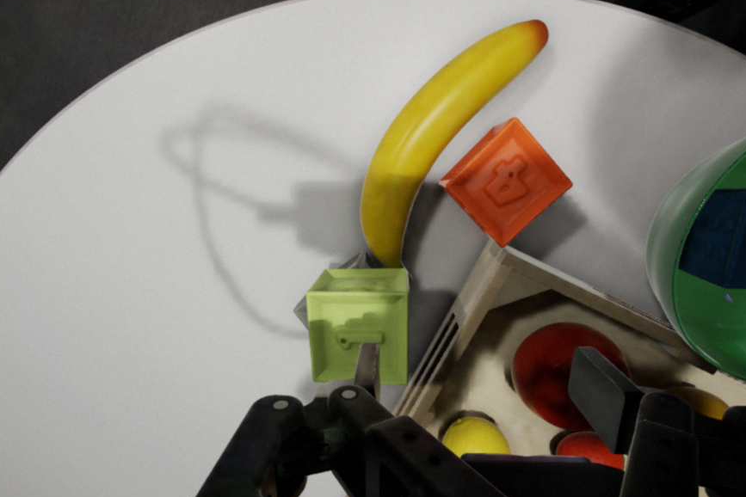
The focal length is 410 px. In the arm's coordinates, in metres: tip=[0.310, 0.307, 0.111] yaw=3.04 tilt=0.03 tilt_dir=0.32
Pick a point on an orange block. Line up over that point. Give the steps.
Orange block: pixel (499, 163)
Where the gripper would land: (440, 266)
Gap right in the image ≈ 0.027 m
Gap up in the image ≈ 0.075 m
Image right, in the arm's axes = (cos(yaw), sin(yaw)) = (cos(3.04), sin(3.04)) = (-0.995, 0.101)
Image up, in the arm's axes = (-sin(yaw), cos(yaw)) = (-0.101, -0.995)
Move = gap right · image right + gap up · image up = 0.027 · (-0.995, 0.101) + 0.075 · (-0.101, -0.995) = (-0.034, -0.072) m
Goal = tip + move = (0.310, 0.307) + (-0.034, -0.072) = (0.276, 0.235) m
Length of the move = √((-0.034)² + (-0.072)²) = 0.080 m
Already lined up (within 0.02 m)? 0.080 ≥ 0.02, so no
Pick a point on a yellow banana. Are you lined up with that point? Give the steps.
Yellow banana: pixel (414, 136)
Where the gripper would land: (440, 266)
Gap right in the image ≈ -0.023 m
Gap up in the image ≈ 0.090 m
Image right, in the arm's axes = (cos(yaw), sin(yaw)) = (cos(3.04), sin(3.04)) = (-0.995, 0.101)
Image up, in the arm's axes = (-sin(yaw), cos(yaw)) = (-0.101, -0.995)
Move = gap right · image right + gap up · image up = -0.023 · (-0.995, 0.101) + 0.090 · (-0.101, -0.995) = (0.014, -0.092) m
Goal = tip + move = (0.310, 0.307) + (0.014, -0.092) = (0.324, 0.215) m
Length of the move = √(0.014² + (-0.092)²) = 0.093 m
Lined up (within 0.02 m)? 0.093 ≥ 0.02, so no
